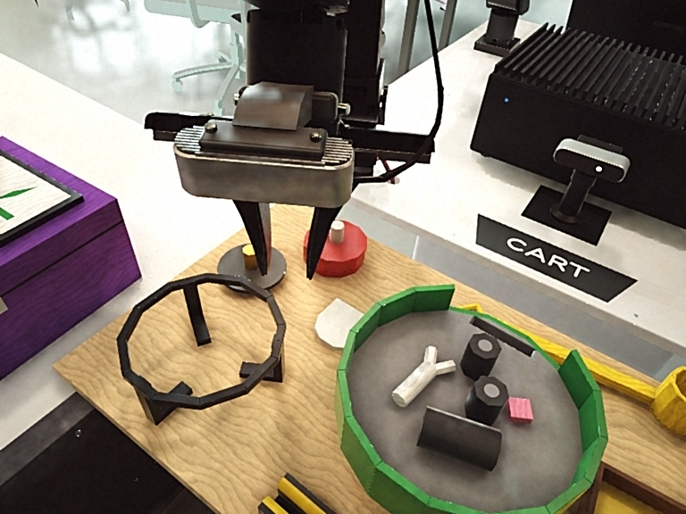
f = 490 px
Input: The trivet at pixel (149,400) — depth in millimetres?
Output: Approximately 308 millimetres
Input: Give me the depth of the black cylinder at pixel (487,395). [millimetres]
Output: Approximately 291 millimetres
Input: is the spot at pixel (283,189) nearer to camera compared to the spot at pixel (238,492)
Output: Yes
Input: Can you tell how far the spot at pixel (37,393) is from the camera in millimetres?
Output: Approximately 367 millimetres
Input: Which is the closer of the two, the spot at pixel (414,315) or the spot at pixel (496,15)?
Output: The spot at pixel (414,315)
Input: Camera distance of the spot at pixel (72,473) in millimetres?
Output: Approximately 371 millimetres
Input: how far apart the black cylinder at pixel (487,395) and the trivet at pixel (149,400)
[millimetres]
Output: Approximately 208 millimetres
